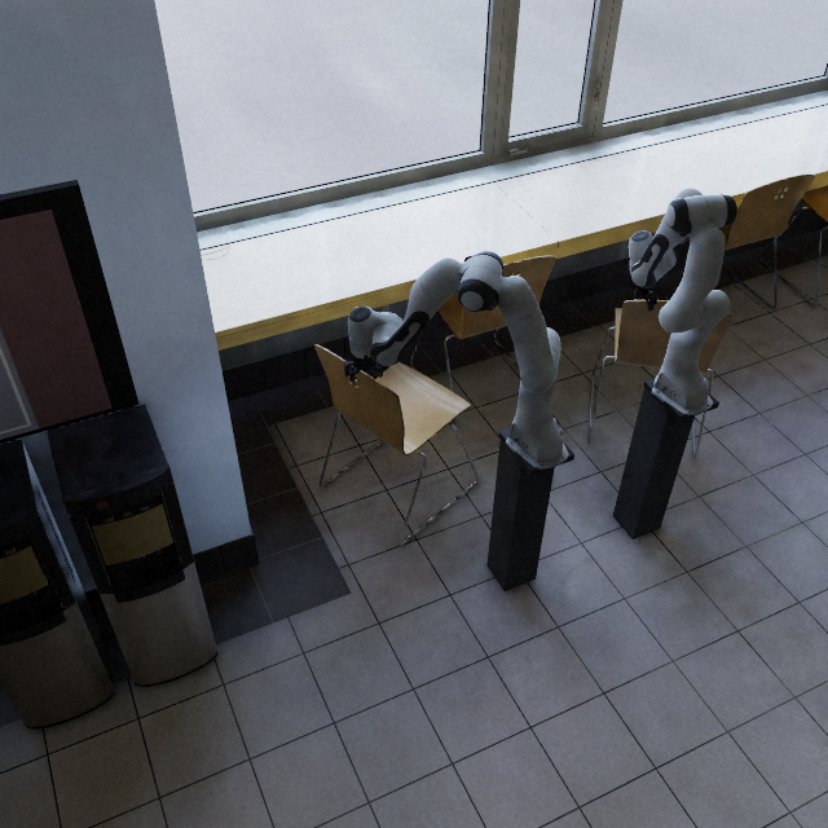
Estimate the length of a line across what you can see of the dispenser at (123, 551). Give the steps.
Actual span ≈ 30.0 cm
Edges: (86, 562), (187, 534)
Span in the image = √((187 - 86)² + (562 - 534)²) = 105 px
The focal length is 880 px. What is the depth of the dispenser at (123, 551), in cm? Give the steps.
Depth = focal length × actual span / span in the image = 880 × 30.0 / 105 = 251.4 cm
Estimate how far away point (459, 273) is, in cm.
259.7
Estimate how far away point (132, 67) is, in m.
2.128
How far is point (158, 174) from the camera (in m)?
2.322
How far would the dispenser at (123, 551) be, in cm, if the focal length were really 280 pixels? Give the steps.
Depth = focal length × actual span / span in the image = 280 × 30.0 / 105 = 80.0 cm
